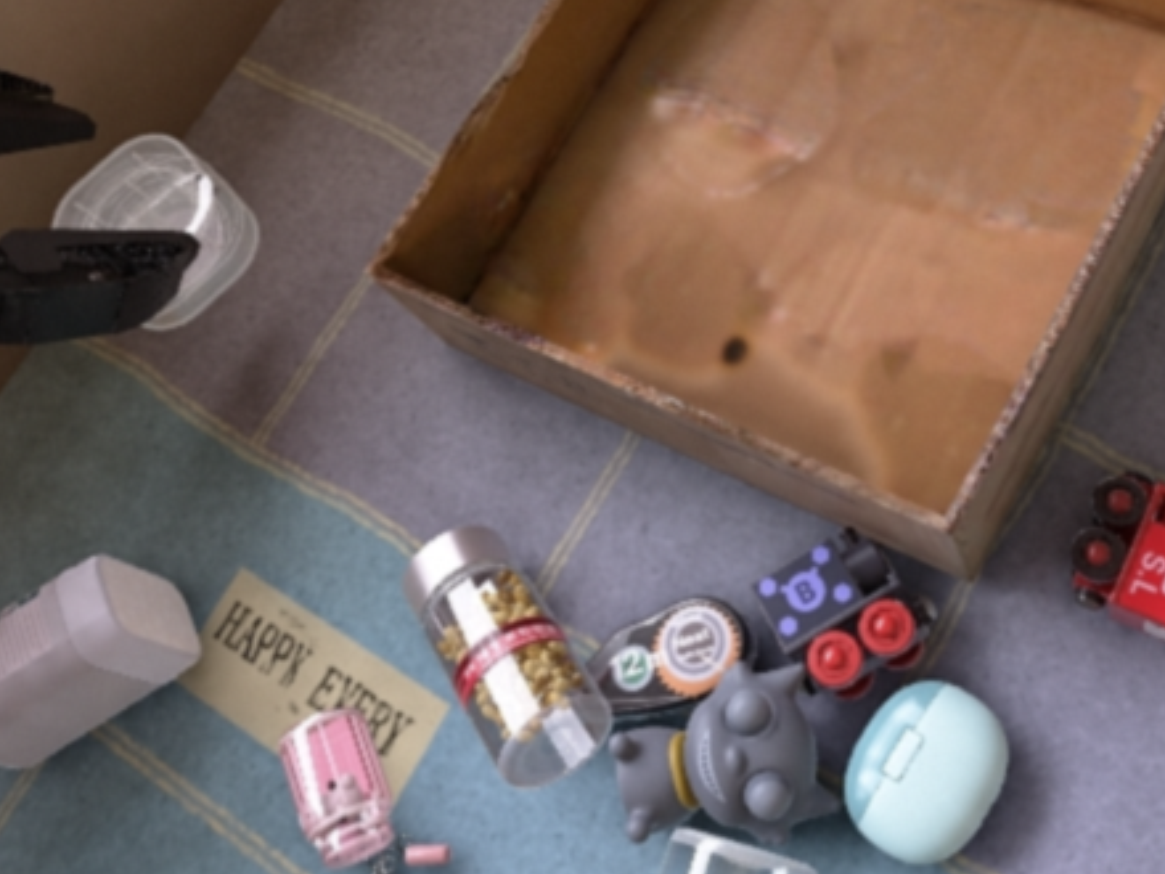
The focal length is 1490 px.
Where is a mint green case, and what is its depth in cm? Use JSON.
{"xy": [928, 740], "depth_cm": 50.1}
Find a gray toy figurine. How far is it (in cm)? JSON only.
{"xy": [769, 742], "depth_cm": 50.0}
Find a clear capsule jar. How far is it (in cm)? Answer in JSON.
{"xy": [533, 697], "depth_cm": 50.4}
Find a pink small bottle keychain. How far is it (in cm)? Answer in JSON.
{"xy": [358, 825], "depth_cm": 53.3}
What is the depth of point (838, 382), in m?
0.575
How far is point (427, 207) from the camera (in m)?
0.580
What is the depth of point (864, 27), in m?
0.639
